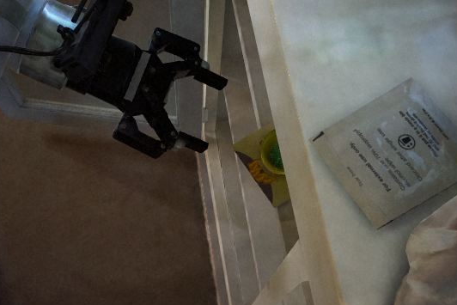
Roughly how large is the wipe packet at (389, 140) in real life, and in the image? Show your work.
Real size: about 6.5 cm
Edges: (367, 103), (426, 200)
Size in pixels = sqrt((426 - 367)^2 + (200 - 103)^2) = 114 px
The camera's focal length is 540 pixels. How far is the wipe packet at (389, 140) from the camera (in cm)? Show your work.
Depth = focal length * real size / size in pixels = 540 * 6.5 / 114 = 30.8 cm
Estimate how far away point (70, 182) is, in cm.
138.3
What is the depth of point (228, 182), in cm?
131.4
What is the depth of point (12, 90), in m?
1.209
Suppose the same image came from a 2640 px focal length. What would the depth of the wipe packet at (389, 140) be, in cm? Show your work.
Depth = focal length * real size / size in pixels = 2640 * 6.5 / 114 = 150.5 cm
